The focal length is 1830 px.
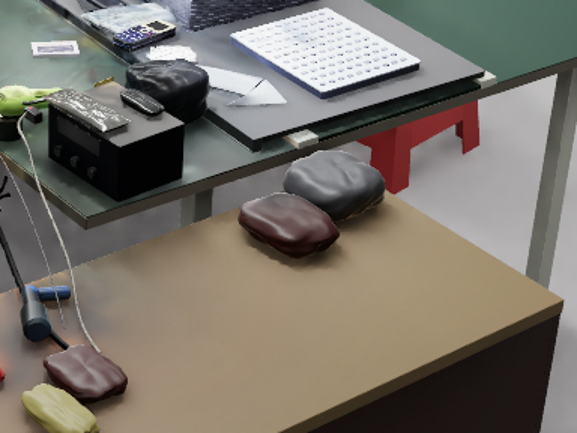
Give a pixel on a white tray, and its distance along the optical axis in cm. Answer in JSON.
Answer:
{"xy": [253, 45], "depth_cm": 339.2}

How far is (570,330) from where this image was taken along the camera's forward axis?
418.1cm

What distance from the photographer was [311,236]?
2.963 m

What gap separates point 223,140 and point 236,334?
19.31 inches

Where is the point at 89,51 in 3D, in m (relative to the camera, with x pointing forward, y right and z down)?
(3.426, -0.373, -0.308)

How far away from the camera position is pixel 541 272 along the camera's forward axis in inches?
152.22

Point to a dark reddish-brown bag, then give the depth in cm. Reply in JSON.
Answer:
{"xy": [289, 230], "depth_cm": 296.3}

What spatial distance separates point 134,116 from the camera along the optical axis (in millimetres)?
2997

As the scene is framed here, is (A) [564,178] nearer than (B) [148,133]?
No

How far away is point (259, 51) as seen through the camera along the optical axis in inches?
132.75

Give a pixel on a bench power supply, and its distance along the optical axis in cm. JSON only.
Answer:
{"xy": [120, 154], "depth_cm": 291.2}

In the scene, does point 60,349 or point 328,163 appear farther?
point 328,163

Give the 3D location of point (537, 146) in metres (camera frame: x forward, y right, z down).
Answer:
(4.940, 0.671, -0.189)

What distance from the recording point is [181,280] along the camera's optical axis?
114.33 inches

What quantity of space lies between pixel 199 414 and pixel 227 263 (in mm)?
407

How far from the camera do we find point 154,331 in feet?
9.107

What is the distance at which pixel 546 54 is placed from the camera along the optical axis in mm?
3555

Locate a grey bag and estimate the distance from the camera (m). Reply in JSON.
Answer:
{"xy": [352, 178], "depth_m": 3.087}

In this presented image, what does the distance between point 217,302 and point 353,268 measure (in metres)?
0.251

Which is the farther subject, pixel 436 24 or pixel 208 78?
pixel 436 24

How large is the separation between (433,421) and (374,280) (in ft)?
0.839
